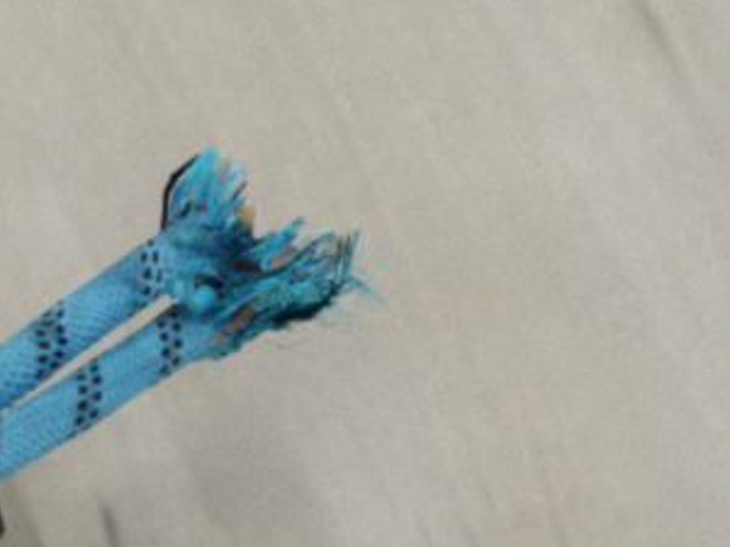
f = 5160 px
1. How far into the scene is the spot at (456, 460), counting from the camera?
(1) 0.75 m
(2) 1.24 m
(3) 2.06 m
(2)
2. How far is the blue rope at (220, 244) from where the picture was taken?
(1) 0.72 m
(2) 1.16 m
(2)
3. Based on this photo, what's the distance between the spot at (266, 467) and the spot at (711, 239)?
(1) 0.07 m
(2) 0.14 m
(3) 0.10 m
(2)
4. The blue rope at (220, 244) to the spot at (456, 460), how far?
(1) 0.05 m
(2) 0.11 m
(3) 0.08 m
(2)
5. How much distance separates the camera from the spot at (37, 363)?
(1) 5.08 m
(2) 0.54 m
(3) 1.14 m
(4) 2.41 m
(3)
